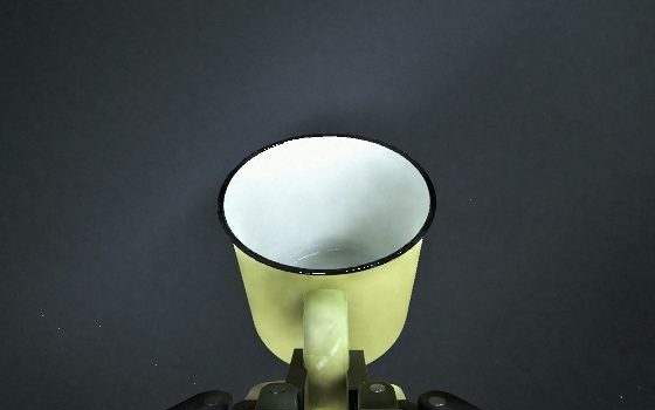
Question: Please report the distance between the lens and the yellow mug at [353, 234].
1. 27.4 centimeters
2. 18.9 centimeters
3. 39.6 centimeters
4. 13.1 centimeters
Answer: 1

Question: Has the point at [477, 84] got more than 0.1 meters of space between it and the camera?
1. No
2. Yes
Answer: 2

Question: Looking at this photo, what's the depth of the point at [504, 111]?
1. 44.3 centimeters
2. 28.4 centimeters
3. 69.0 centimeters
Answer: 2

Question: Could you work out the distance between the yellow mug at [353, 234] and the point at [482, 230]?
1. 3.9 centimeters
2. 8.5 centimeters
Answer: 2

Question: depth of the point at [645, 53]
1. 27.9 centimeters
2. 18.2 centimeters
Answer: 1

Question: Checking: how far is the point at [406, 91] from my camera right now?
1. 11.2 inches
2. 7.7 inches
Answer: 1

